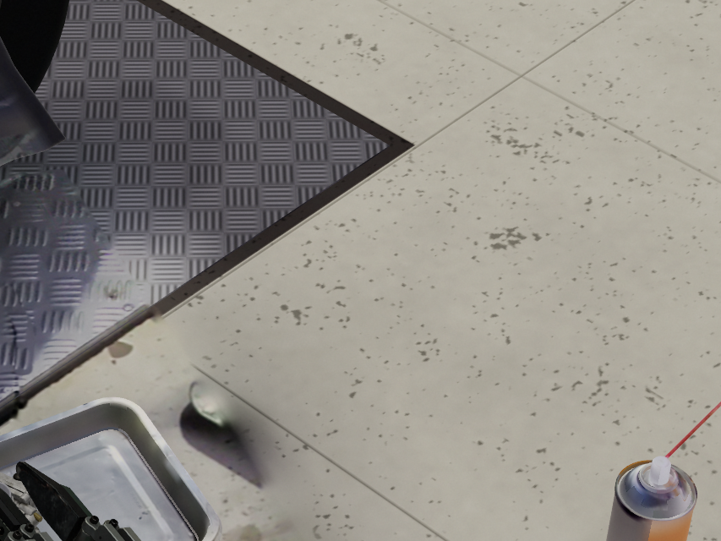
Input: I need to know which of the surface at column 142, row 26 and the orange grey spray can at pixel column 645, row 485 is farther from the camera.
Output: The surface at column 142, row 26 is more distant.
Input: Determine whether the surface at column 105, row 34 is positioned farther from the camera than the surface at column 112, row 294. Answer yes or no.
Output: yes
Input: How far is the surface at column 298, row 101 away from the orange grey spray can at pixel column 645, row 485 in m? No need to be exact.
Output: ~0.8 m
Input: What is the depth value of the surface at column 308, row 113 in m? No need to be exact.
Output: Depth: 2.3 m.
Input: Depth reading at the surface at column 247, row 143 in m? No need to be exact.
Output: Maybe 2.2 m.
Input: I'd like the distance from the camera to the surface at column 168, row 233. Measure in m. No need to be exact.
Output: Roughly 2.1 m from the viewpoint.
